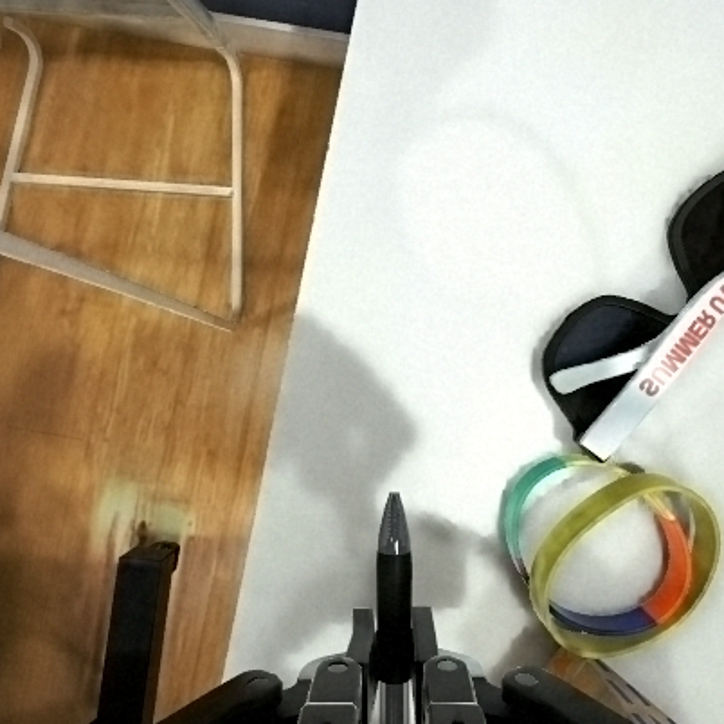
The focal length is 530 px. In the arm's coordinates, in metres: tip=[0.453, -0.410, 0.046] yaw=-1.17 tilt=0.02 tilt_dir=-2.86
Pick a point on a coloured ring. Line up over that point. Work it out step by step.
Coloured ring: pixel (638, 624)
Going straight down, the gripper lands at: (394, 600)
Gap right in the image ≈ 0.090 m
Gap up in the image ≈ -0.005 m
Image right, in the arm's axes = (cos(yaw), sin(yaw)) = (cos(-1.17), sin(-1.17)) = (0.390, -0.921)
Image up, in the arm's axes = (-sin(yaw), cos(yaw)) = (0.921, 0.390)
Move = gap right × image right + gap up × image up = 0.090 × (0.390, -0.921) + (-0.005) × (0.921, 0.390) = (0.030, -0.085) m
Target = tip + move = (0.453, -0.410) + (0.030, -0.085) = (0.483, -0.495) m
Length of the move = √(0.030² + (-0.085)²) = 0.090 m
Lined up before moving (within 0.02 m)? 0.090 ≥ 0.02, so no
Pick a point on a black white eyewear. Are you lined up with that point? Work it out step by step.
Black white eyewear: pixel (582, 373)
Going straight down, the gripper lands at: (394, 600)
Gap right in the image ≈ 0.070 m
Gap up in the image ≈ 0.089 m
Image right, in the arm's axes = (cos(yaw), sin(yaw)) = (cos(-1.17), sin(-1.17)) = (0.390, -0.921)
Image up, in the arm's axes = (-sin(yaw), cos(yaw)) = (0.921, 0.390)
Move = gap right × image right + gap up × image up = 0.070 × (0.390, -0.921) + 0.089 × (0.921, 0.390) = (0.109, -0.030) m
Target = tip + move = (0.453, -0.410) + (0.109, -0.030) = (0.562, -0.440) m
Length of the move = √(0.109² + (-0.030)²) = 0.113 m
Lined up (within 0.02 m)? 0.113 ≥ 0.02, so no
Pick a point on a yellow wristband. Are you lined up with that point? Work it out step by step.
Yellow wristband: pixel (562, 530)
Going straight down, the gripper lands at: (394, 600)
Gap right in the image ≈ 0.060 m
Gap up in the image ≈ 0.033 m
Image right, in the arm's axes = (cos(yaw), sin(yaw)) = (cos(-1.17), sin(-1.17)) = (0.390, -0.921)
Image up, in the arm's axes = (-sin(yaw), cos(yaw)) = (0.921, 0.390)
Move = gap right × image right + gap up × image up = 0.060 × (0.390, -0.921) + 0.033 × (0.921, 0.390) = (0.054, -0.042) m
Target = tip + move = (0.453, -0.410) + (0.054, -0.042) = (0.507, -0.452) m
Length of the move = √(0.054² + (-0.042)²) = 0.068 m
Lined up (within 0.02 m)? 0.068 ≥ 0.02, so no
